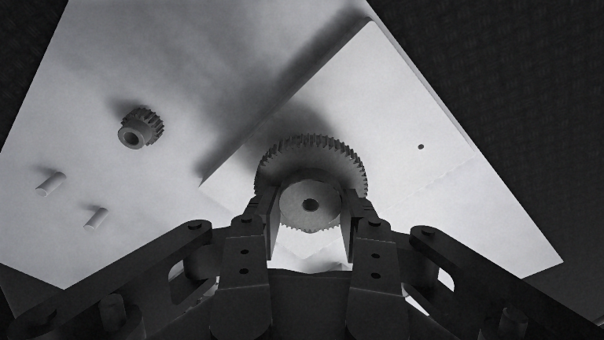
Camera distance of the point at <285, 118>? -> ~168mm
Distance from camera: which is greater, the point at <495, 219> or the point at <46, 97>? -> the point at <495, 219>
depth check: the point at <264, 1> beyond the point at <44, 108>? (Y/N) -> N
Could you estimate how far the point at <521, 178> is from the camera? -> ~211mm
